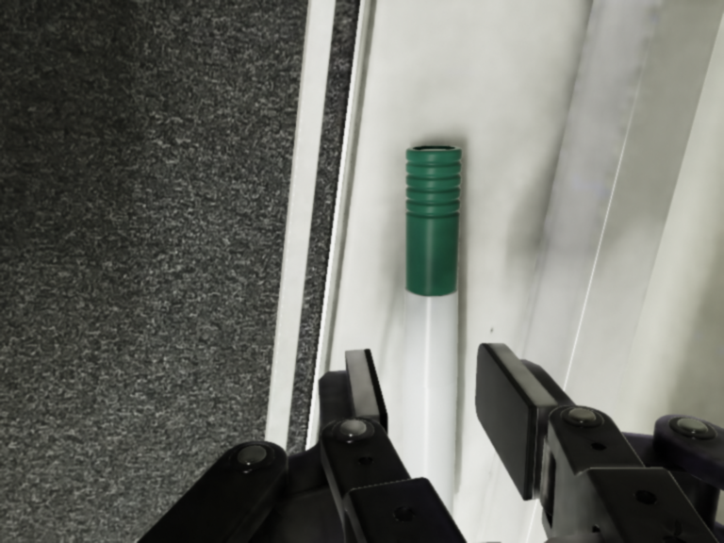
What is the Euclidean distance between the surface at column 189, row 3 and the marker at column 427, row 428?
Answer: 71 cm.
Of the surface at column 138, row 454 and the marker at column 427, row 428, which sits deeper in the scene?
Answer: The surface at column 138, row 454.
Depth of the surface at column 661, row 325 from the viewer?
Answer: 52 cm.
